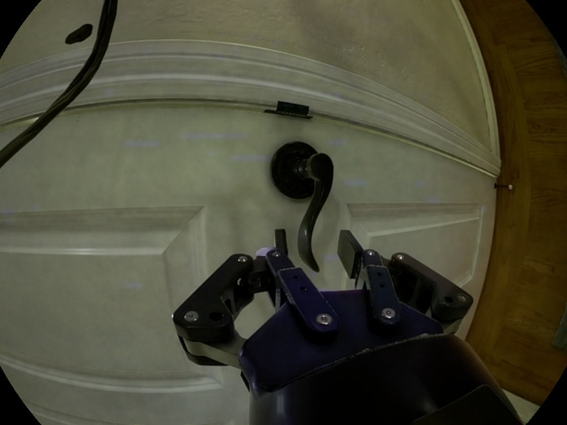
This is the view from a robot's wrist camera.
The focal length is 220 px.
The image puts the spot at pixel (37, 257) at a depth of 5.3 inches.
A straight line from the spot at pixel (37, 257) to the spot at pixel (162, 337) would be 7.1 inches long.
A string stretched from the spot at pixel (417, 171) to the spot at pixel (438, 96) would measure 8.2 inches.
